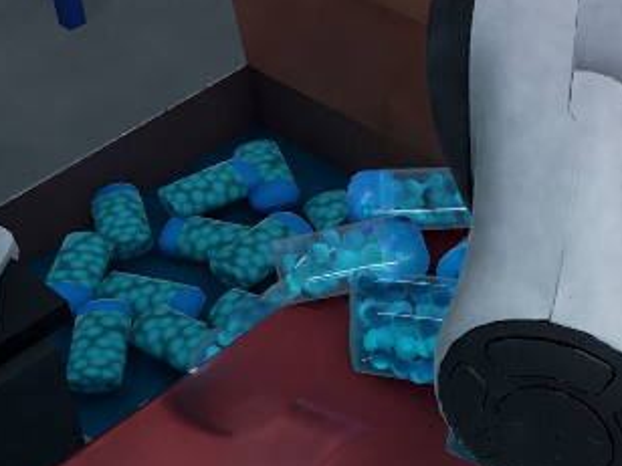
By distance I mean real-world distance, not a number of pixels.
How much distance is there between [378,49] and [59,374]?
1.173 feet

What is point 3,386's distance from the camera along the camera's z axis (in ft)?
1.872

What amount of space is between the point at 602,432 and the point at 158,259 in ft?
2.016

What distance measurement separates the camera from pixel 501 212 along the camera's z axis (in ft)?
1.077

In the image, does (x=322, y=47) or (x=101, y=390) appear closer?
(x=101, y=390)

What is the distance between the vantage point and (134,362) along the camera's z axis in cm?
83.2

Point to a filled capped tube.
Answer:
(312,257)

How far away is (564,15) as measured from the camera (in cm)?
31.4

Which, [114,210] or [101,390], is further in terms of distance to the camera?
[114,210]

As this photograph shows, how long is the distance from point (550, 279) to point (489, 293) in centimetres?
1.7

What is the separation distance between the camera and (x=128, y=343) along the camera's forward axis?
845 millimetres

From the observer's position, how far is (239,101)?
100.1cm

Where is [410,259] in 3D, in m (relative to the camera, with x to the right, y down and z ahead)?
(0.046, 0.012, 0.585)

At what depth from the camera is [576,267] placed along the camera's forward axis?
31.4 cm

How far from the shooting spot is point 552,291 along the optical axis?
31.5cm

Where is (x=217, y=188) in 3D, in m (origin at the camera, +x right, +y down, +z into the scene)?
(-0.066, -0.031, 0.911)

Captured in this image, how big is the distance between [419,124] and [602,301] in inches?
22.30
